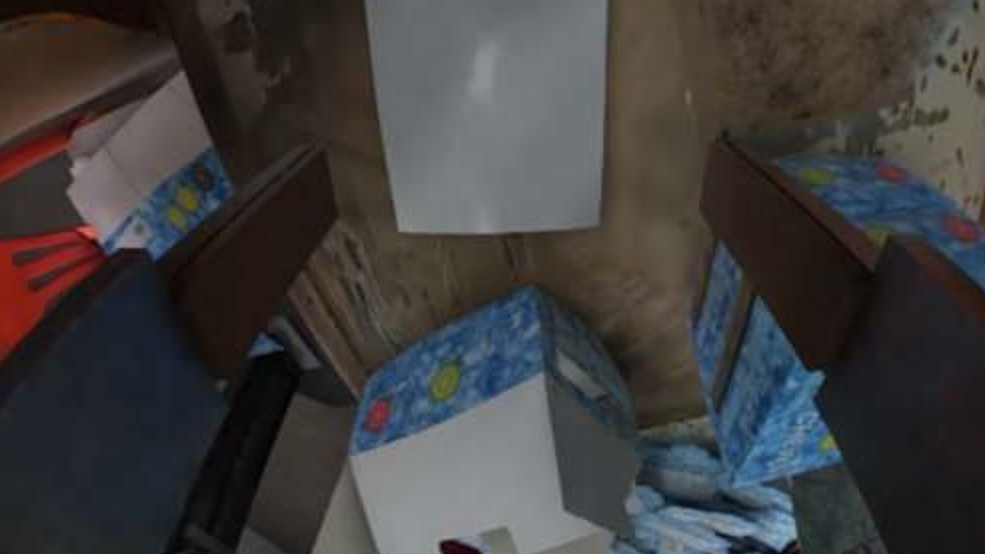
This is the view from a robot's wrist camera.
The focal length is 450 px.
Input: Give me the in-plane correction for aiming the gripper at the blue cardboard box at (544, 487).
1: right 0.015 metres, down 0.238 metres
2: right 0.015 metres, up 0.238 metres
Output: 1
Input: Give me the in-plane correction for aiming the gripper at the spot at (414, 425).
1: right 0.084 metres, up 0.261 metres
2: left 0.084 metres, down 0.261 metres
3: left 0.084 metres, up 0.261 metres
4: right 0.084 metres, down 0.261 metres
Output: 2
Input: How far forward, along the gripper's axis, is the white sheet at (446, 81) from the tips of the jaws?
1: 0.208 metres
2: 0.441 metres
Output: 1
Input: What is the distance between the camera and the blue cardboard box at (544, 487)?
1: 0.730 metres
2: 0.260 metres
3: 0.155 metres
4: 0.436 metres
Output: 2
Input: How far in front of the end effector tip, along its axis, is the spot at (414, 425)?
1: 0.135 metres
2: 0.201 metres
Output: 1
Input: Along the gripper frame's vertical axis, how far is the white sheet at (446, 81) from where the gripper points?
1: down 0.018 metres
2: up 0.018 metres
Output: 1
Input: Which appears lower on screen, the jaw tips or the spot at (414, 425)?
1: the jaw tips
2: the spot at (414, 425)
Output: 2
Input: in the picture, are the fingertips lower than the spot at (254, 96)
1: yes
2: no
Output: 1
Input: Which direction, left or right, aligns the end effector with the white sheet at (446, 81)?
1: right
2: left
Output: 2
